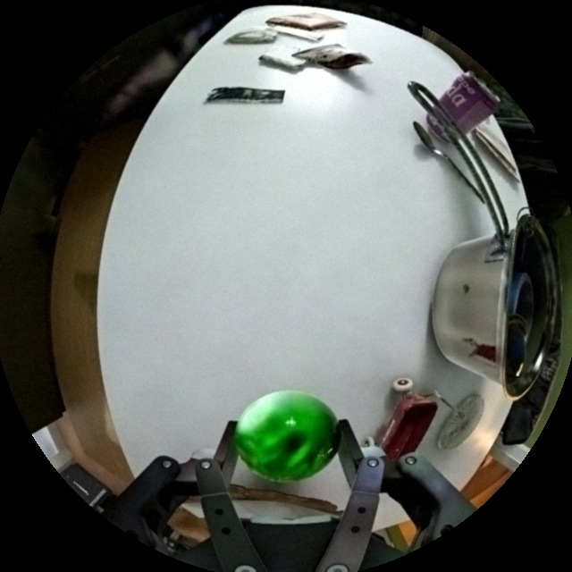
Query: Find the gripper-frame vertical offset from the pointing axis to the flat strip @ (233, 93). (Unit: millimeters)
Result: 354 millimeters up
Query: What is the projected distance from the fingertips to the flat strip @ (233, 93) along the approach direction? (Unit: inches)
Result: about 2.9 inches
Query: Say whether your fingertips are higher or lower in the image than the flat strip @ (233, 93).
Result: lower
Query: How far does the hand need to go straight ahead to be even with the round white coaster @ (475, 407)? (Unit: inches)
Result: about 2.3 inches
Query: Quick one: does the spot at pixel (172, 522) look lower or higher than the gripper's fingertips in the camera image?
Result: lower
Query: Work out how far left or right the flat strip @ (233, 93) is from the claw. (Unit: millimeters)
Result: 72 millimeters to the left
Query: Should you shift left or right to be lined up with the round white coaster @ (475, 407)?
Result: right
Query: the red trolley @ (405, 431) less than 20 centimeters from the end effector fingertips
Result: yes
